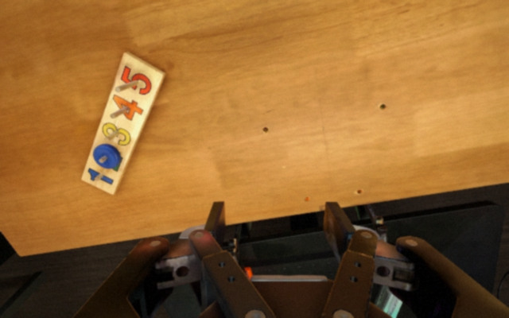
The sideways and vertical offset from the gripper's axis to the surface at column 48, row 100 is 30.7cm to the left and 5.4cm up.
The surface at column 51, row 54 is located 38.1cm from the end effector's fingertips.
The axial distance from the jaws to the surface at column 183, row 194 is 25.1cm.
The axial distance from the jaws to the surface at column 48, row 100 is 23.9cm.
In this image, the surface at column 183, row 194 sits on the gripper's left.
